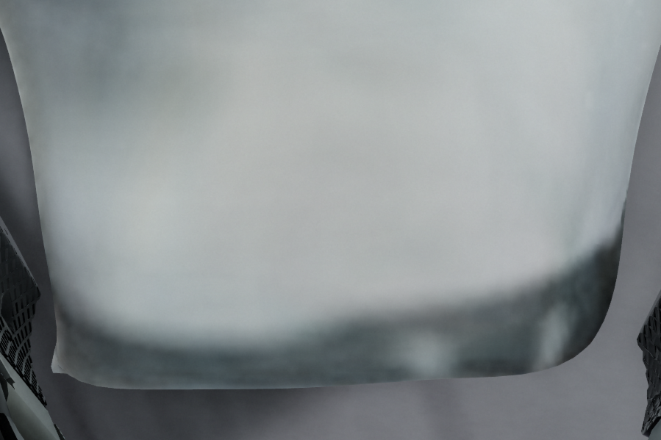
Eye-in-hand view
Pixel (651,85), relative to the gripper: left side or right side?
right
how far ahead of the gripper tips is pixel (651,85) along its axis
1.3 centimeters
